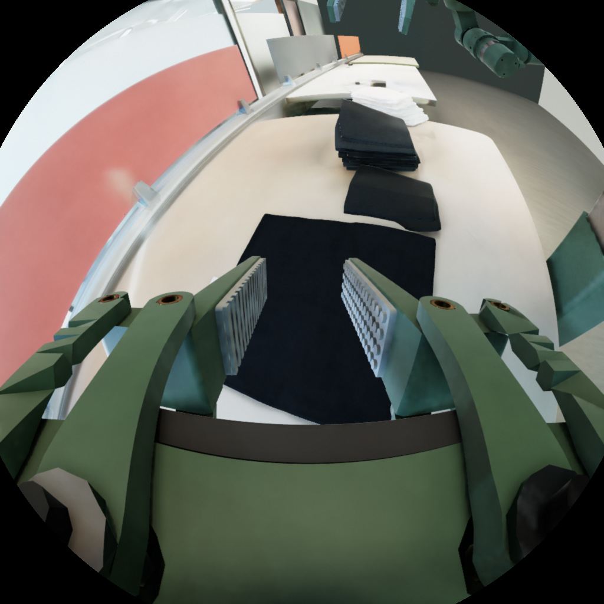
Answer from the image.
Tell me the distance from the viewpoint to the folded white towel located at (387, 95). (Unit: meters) 0.504 meters
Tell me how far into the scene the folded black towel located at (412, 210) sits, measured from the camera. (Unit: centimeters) 35.7 centimeters
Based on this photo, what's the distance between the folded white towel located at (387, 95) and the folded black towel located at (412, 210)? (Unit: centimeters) 52.9 centimeters
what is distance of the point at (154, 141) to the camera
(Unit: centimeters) 47.9 centimeters
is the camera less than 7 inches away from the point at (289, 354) no
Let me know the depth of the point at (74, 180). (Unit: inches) 12.2 inches
